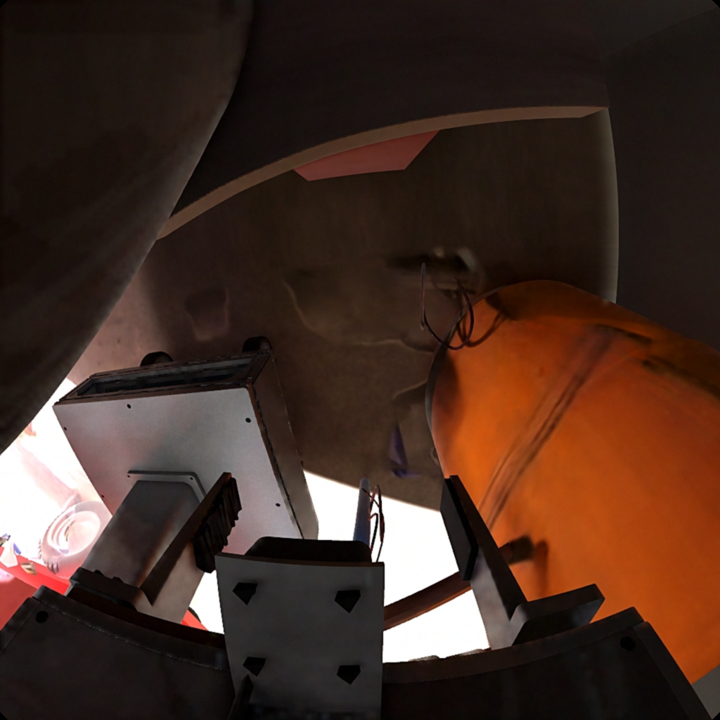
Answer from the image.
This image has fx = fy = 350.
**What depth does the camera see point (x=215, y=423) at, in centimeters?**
approximately 55 centimeters

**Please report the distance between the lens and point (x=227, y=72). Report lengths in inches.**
approximately 4 inches

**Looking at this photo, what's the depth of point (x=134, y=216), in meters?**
approximately 0.07 meters

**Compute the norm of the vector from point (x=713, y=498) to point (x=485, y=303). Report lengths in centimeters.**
approximately 64 centimeters

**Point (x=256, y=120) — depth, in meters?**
approximately 0.15 meters

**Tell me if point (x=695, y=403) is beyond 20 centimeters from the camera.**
yes

